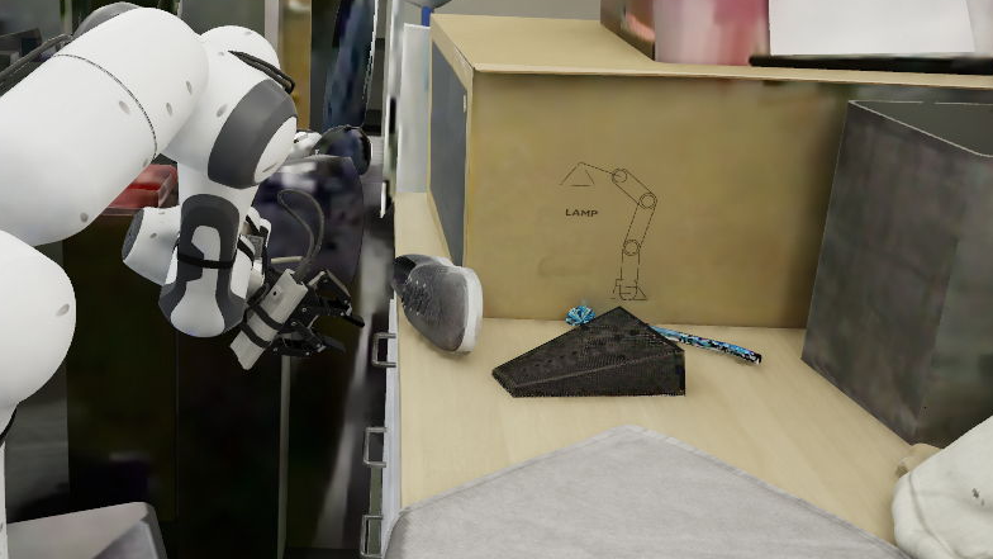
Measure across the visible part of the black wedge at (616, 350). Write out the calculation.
Real size ≈ 17.7 cm
Edges: (525, 352), (683, 350)
Size in the image = √((683 - 525)² + (352 - 350)²) = 158 px
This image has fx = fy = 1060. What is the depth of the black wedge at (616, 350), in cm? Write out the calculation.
Distance from the camera = focal length · real size / size in the image = 1060 · 17.7 / 158 = 118.7 cm
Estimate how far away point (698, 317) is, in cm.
136.7
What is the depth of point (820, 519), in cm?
95.1
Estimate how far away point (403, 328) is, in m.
1.32
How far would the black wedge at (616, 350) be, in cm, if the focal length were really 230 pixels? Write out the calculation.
Distance from the camera = focal length · real size / size in the image = 230 · 17.7 / 158 = 25.8 cm
